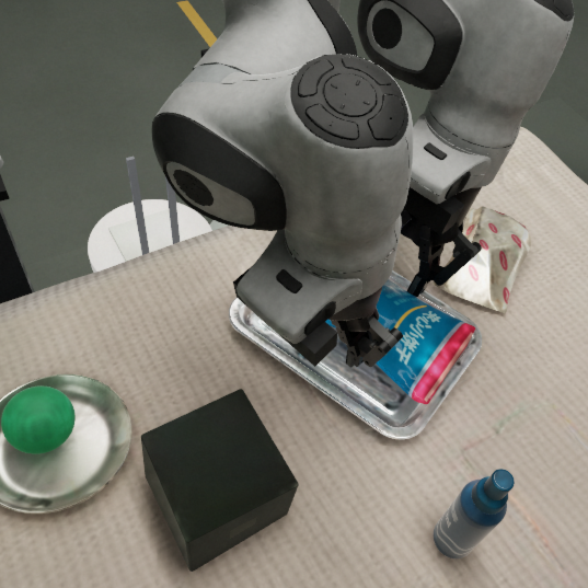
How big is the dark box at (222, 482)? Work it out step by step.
Actual size ≈ 12.7 cm
Opposite edges: (189, 411), (249, 537)
Apparent size = sqrt((249 - 189)^2 + (537 - 411)^2) = 140 px
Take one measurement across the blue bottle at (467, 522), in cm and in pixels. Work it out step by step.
Actual size ≈ 3.9 cm
Opposite edges: (449, 506), (484, 537)
Apparent size = sqrt((484 - 449)^2 + (537 - 506)^2) = 47 px
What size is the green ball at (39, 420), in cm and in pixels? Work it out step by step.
Actual size ≈ 6.1 cm
Opposite edges: (14, 395), (62, 443)
Apparent size = sqrt((62 - 14)^2 + (443 - 395)^2) = 68 px
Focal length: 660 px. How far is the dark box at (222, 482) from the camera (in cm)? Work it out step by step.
Distance = focal length * actual size / apparent size = 660 * 12.7 / 140 = 59.9 cm
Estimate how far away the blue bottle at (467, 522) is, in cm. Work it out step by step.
Distance = focal length * actual size / apparent size = 660 * 3.9 / 47 = 54.8 cm
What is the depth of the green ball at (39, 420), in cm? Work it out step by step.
Distance = focal length * actual size / apparent size = 660 * 6.1 / 68 = 59.2 cm
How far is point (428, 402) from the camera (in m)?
0.666
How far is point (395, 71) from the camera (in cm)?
57.5
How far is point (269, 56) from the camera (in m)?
0.438
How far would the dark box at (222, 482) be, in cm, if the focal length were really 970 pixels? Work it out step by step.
Distance = focal length * actual size / apparent size = 970 * 12.7 / 140 = 88.0 cm
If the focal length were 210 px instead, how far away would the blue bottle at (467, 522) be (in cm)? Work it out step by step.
Distance = focal length * actual size / apparent size = 210 * 3.9 / 47 = 17.4 cm
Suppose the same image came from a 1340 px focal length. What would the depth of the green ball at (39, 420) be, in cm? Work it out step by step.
Distance = focal length * actual size / apparent size = 1340 * 6.1 / 68 = 120.2 cm
